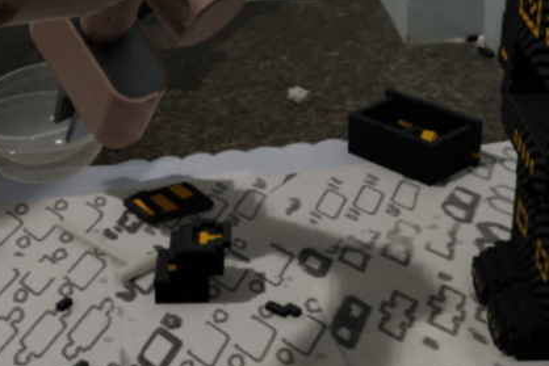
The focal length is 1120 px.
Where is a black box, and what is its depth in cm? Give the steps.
Position in the image: (427, 165)
Edge pixels: (348, 115), (479, 161)
Size in the image = √((479 - 348)² + (161 - 115)²) = 139 px
Physical size ≈ 14.0 cm
Depth = focal length × physical size / size in the image = 1120 × 14.0 / 139 = 112.8 cm
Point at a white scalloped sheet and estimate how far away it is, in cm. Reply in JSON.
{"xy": [164, 167], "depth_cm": 116.1}
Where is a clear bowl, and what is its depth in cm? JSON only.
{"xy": [16, 168], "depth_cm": 110.3}
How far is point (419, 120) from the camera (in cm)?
117.0
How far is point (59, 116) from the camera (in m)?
1.065
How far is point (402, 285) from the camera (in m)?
0.944
